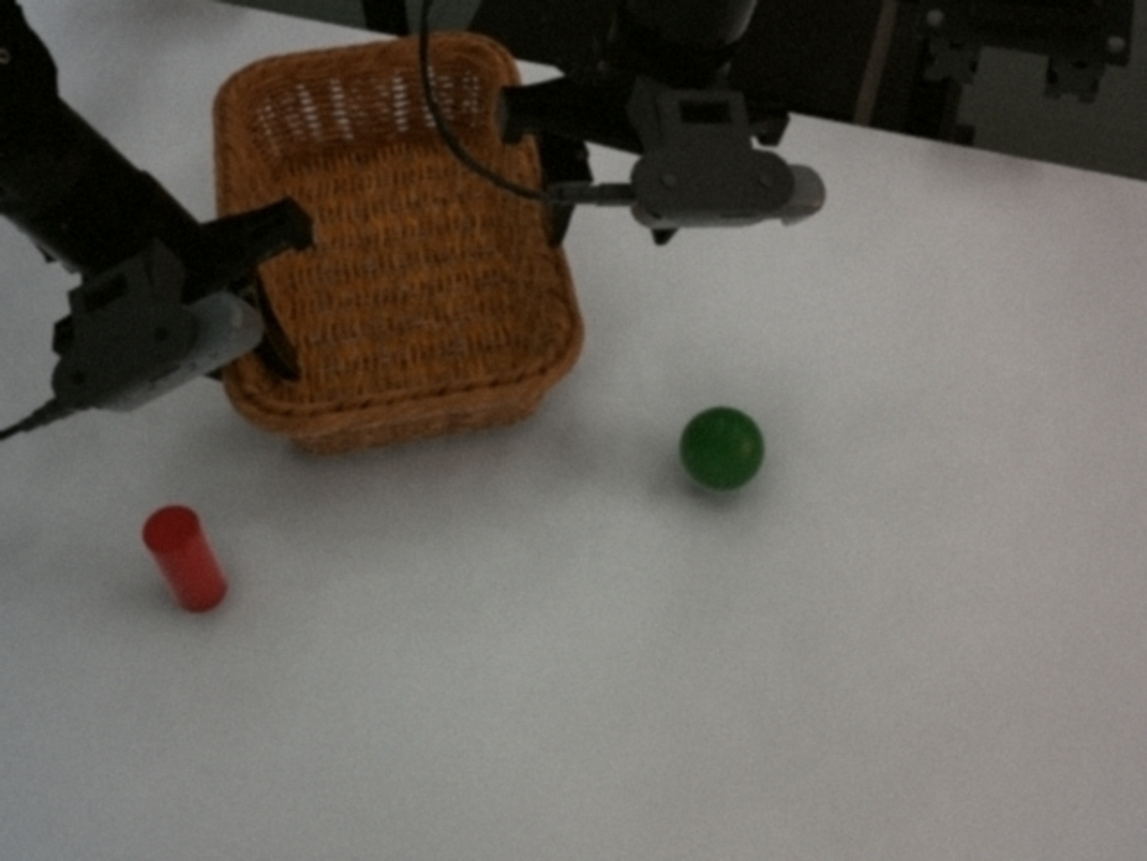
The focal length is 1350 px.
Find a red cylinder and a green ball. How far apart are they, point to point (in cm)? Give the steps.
Red cylinder: pixel (194, 574), depth ≈ 64.9 cm
Green ball: pixel (724, 443), depth ≈ 67.8 cm
Difference across the image ≈ 26.7 cm
Depth difference = 67.8 − 64.9 = 2.9 cm
Distance = √(difference across the image² + depth difference²) = √(26.7² + 2.9²) = 26.9 cm
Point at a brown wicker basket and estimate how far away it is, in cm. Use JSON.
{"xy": [450, 409], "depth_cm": 66.9}
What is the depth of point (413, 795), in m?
0.62
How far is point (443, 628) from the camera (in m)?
0.67
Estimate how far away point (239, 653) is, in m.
0.66
